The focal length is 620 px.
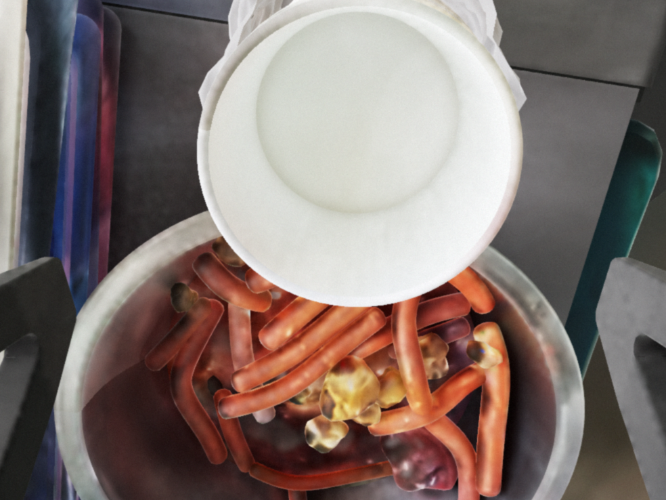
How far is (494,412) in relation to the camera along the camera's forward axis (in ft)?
1.563

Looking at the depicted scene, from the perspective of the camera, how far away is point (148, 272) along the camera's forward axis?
389 mm

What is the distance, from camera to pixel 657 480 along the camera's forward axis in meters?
0.097

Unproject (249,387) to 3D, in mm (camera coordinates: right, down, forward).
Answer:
(-61, 100, 449)

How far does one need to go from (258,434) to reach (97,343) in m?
0.193

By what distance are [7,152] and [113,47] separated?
146 mm

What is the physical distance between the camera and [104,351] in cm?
44.6

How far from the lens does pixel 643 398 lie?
0.330 ft

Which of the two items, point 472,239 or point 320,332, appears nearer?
point 472,239

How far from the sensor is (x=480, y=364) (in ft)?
1.532

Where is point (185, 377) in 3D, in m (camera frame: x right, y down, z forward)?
(-0.114, 0.098, 0.478)

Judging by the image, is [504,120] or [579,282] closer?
[504,120]

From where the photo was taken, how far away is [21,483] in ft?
0.324

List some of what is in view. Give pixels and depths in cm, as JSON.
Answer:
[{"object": "orange stick", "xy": [494, 444], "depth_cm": 47.9}]

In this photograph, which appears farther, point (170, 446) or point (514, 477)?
point (170, 446)

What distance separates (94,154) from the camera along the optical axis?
15.42 inches

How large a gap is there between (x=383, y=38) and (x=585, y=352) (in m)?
0.468

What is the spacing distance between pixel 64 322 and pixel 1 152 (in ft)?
0.717
